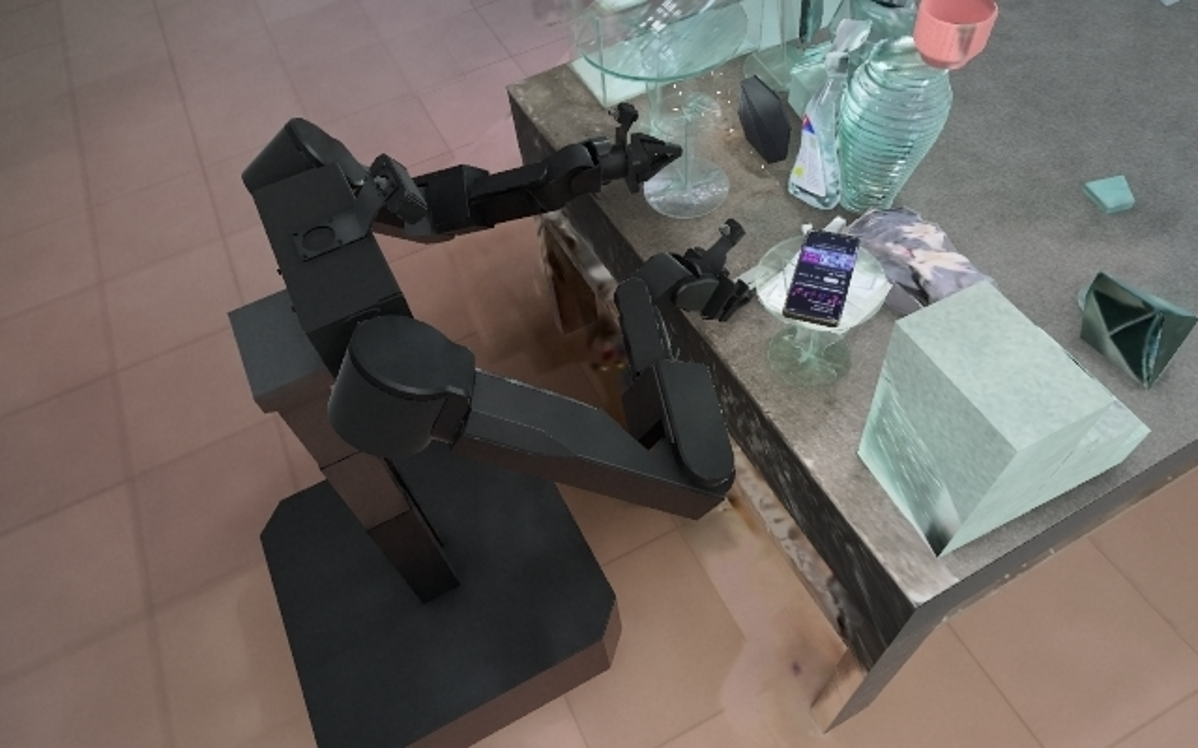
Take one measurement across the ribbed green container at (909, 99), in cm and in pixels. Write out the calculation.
Real size ≈ 15.5 cm
Opposite edges: (853, 71), (946, 118)
Apparent size = sqrt((946 - 853)^2 + (118 - 71)^2) = 104 px
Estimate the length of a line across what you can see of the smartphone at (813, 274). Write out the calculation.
Real size ≈ 7.3 cm
Opposite edges: (794, 270), (849, 284)
Apparent size = sqrt((849 - 794)^2 + (284 - 270)^2) = 57 px
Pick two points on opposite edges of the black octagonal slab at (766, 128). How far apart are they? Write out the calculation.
Real size ≈ 15.4 cm
Opposite edges: (749, 76), (778, 162)
Apparent size = sqrt((778 - 749)^2 + (162 - 76)^2) = 91 px
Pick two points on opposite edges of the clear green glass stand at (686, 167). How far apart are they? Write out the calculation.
Real size ≈ 20.5 cm
Opposite edges: (686, 92), (686, 218)
Apparent size = 218 - 92 = 126 px
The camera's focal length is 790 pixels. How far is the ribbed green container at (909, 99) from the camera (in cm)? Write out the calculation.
Distance = focal length * real size / apparent size = 790 * 15.5 / 104 = 117.7 cm
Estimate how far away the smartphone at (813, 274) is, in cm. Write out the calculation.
Distance = focal length * real size / apparent size = 790 * 7.3 / 57 = 101.2 cm
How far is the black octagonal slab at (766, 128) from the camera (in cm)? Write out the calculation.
Distance = focal length * real size / apparent size = 790 * 15.4 / 91 = 133.7 cm
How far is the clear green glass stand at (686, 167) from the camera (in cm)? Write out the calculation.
Distance = focal length * real size / apparent size = 790 * 20.5 / 126 = 128.5 cm
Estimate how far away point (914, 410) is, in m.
0.88
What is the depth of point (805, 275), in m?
1.03
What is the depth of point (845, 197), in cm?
133.3
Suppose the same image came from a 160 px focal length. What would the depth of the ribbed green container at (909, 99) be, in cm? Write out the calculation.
Distance = focal length * real size / apparent size = 160 * 15.5 / 104 = 23.8 cm
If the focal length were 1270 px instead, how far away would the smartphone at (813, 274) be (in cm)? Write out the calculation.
Distance = focal length * real size / apparent size = 1270 * 7.3 / 57 = 162.6 cm
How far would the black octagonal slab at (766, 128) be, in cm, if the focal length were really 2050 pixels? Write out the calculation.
Distance = focal length * real size / apparent size = 2050 * 15.4 / 91 = 346.9 cm
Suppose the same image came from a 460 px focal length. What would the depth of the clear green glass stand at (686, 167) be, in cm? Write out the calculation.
Distance = focal length * real size / apparent size = 460 * 20.5 / 126 = 74.8 cm
